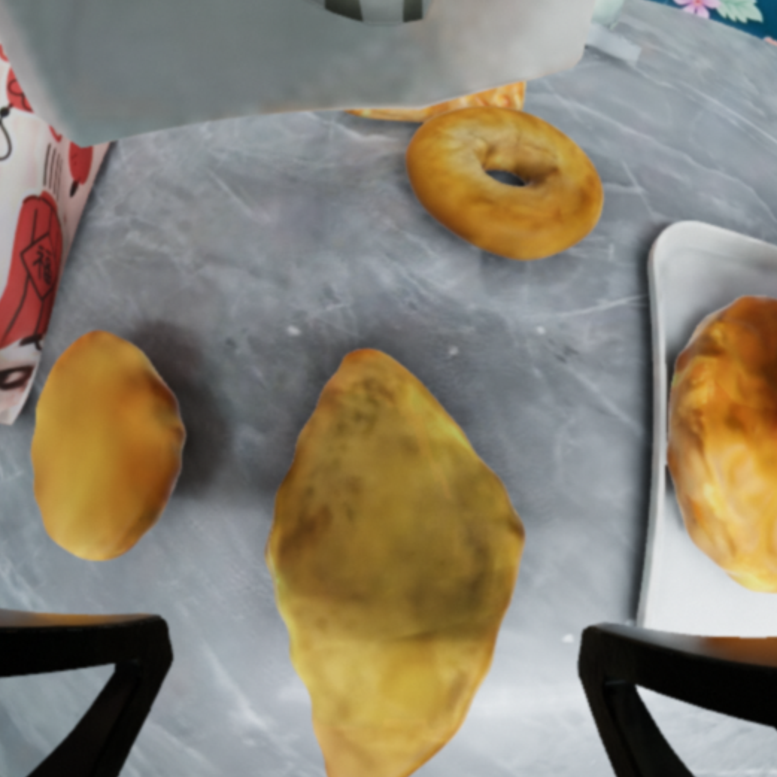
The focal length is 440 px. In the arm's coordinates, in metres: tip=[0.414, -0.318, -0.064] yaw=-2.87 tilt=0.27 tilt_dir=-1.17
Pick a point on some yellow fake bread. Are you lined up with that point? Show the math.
Yellow fake bread: pixel (384, 533)
Where the gripper would land: (382, 632)
Offset right in the image: about -0.001 m
Offset up in the image: about 0.027 m
Image right, in the arm's axes = (cos(yaw), sin(yaw)) = (cos(-2.87), sin(-2.87)) = (-0.963, -0.268)
Image up, in the arm's axes = (-sin(yaw), cos(yaw)) = (0.268, -0.963)
Move = offset right * image right + offset up * image up = -0.001 * (-0.963, -0.268) + 0.027 * (0.268, -0.963) = (0.008, -0.026) m
Goal = tip + move = (0.414, -0.318) + (0.008, -0.026) = (0.422, -0.344) m
Length of the move = sqrt(0.008^2 + (-0.026)^2) = 0.027 m
Lined up (within 0.02 m)? 0.027 >= 0.02, so no
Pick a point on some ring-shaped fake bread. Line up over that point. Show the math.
Ring-shaped fake bread: pixel (551, 205)
Where the gripper would land: (382, 632)
Offset right in the image: about 0.067 m
Offset up in the image: about 0.157 m
Image right, in the arm's axes = (cos(yaw), sin(yaw)) = (cos(-2.87), sin(-2.87)) = (-0.963, -0.268)
Image up, in the arm's axes = (-sin(yaw), cos(yaw)) = (0.268, -0.963)
Move = offset right * image right + offset up * image up = 0.067 * (-0.963, -0.268) + 0.157 * (0.268, -0.963) = (-0.022, -0.169) m
Goal = tip + move = (0.414, -0.318) + (-0.022, -0.169) = (0.392, -0.487) m
Length of the move = sqrt((-0.022)^2 + (-0.169)^2) = 0.170 m
Already lined up (within 0.02 m)? 0.170 >= 0.02, so no
